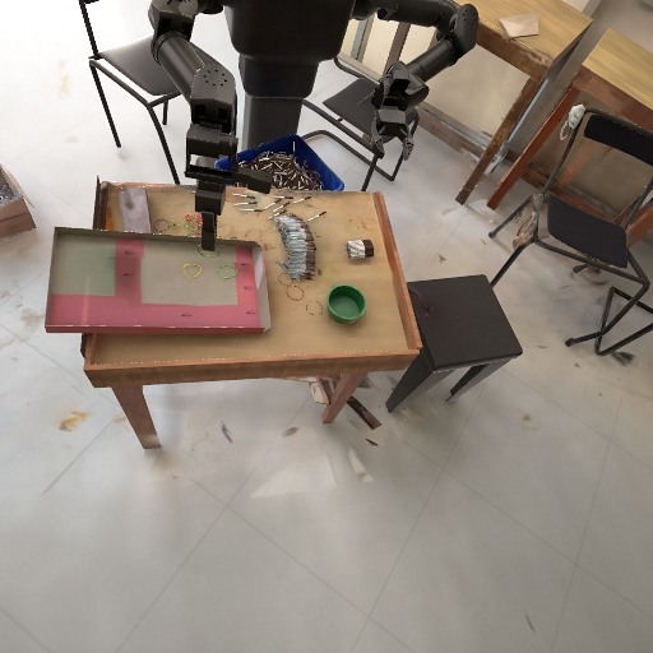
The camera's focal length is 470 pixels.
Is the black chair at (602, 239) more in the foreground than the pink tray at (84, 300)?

No

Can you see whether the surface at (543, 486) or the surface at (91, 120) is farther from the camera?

surface at (91, 120)

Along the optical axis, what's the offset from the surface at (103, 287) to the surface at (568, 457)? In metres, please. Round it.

1.0

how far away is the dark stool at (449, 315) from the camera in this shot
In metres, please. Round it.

1.6

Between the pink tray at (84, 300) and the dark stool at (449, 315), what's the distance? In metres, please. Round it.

1.1

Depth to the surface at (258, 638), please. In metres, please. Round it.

1.5

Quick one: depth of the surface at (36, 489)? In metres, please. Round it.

1.6

